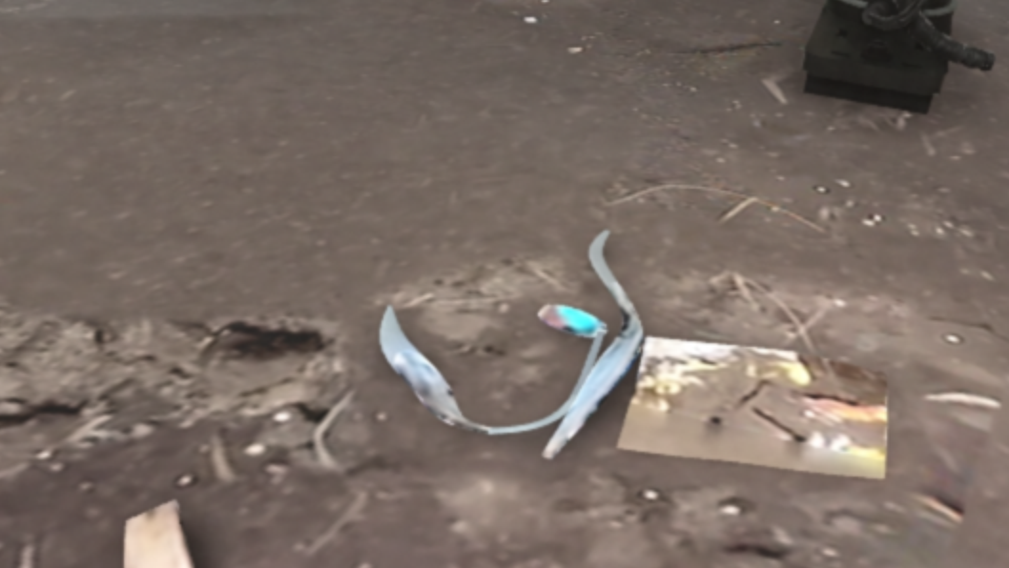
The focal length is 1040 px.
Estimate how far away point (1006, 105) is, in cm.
54.3
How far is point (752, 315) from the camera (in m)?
0.363
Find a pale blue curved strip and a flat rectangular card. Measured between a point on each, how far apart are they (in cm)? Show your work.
Pale blue curved strip: pixel (611, 372), depth ≈ 32.4 cm
Flat rectangular card: pixel (712, 412), depth ≈ 31.2 cm
Gap in the image plane ≈ 3.2 cm
Depth gap = 32.4 - 31.2 = 1.2 cm
Total distance = √(gap in the image plane² + depth gap²) = √(3.2² + 1.2²) = 3.4 cm
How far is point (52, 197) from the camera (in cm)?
41.0
